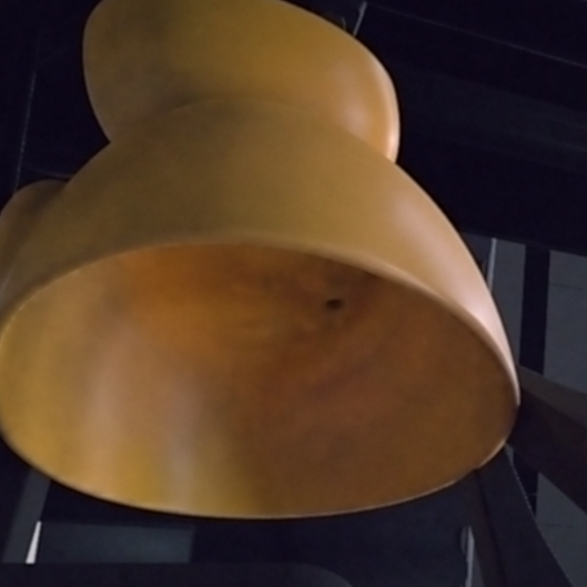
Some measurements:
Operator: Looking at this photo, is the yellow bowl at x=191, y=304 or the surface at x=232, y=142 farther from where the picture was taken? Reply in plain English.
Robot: Looks like the yellow bowl at x=191, y=304.
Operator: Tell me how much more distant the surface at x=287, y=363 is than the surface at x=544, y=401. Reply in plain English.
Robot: Around 69 mm, I think.
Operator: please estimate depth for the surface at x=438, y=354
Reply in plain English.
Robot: About 125 mm from the camera.
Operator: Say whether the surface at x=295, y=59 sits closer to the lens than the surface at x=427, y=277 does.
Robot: no
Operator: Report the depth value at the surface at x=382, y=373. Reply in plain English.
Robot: The surface at x=382, y=373 sits about 147 mm away.
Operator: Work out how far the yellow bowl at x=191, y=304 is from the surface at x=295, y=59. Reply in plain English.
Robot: approx 55 mm
